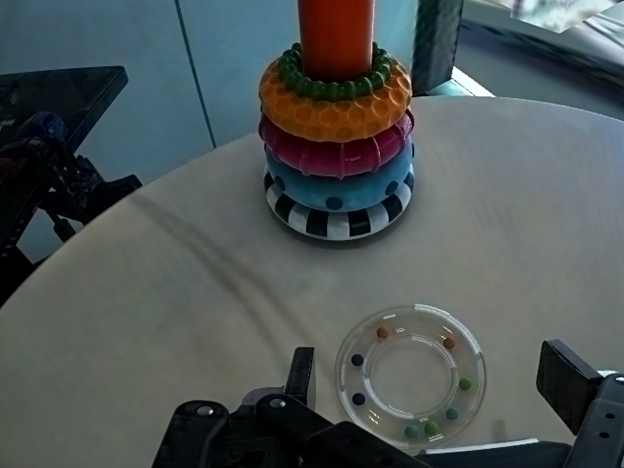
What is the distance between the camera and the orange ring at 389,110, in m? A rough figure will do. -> 0.22
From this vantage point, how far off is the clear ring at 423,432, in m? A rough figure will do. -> 0.19
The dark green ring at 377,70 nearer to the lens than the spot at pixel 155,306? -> yes
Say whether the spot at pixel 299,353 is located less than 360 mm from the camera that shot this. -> yes
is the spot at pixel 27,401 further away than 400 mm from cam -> no
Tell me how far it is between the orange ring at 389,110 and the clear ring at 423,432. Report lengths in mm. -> 163
